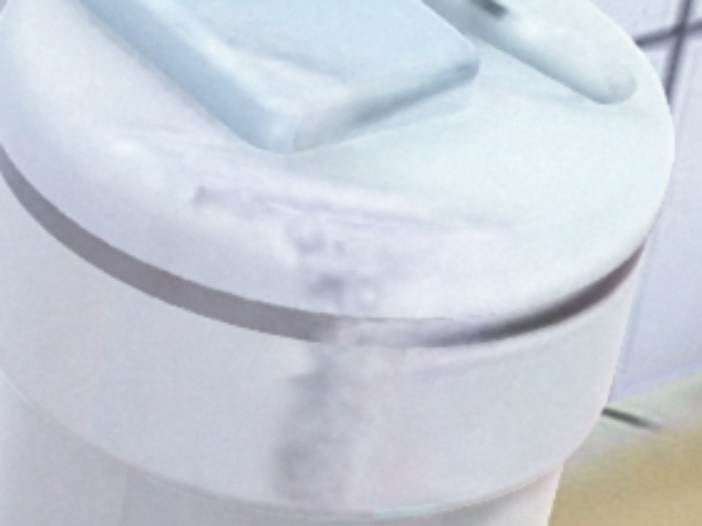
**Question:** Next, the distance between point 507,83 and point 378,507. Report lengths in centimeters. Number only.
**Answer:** 6.2

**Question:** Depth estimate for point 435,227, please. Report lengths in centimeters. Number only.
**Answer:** 56.3

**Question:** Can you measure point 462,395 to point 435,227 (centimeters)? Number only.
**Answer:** 2.7

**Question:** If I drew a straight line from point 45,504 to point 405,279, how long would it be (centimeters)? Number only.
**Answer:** 7.2

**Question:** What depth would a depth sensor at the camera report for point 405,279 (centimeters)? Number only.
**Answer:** 56.1

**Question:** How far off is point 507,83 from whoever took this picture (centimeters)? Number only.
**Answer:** 59.7

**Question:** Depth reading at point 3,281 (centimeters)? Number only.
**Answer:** 59.3

